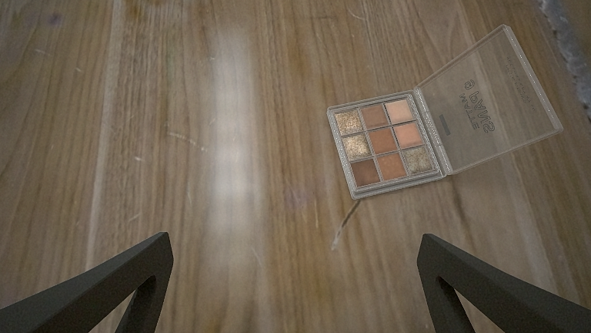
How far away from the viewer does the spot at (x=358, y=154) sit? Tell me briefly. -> I'd say 220 mm.
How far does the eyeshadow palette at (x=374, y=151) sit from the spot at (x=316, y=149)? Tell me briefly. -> About 40 mm, straight-line.
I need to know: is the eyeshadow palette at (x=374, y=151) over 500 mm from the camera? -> No.
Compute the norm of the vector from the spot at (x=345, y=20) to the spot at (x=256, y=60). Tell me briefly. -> Straight line: 80 mm.
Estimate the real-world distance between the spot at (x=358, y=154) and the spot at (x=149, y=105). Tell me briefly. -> The distance is about 155 mm.
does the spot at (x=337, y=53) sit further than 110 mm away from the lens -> Yes.
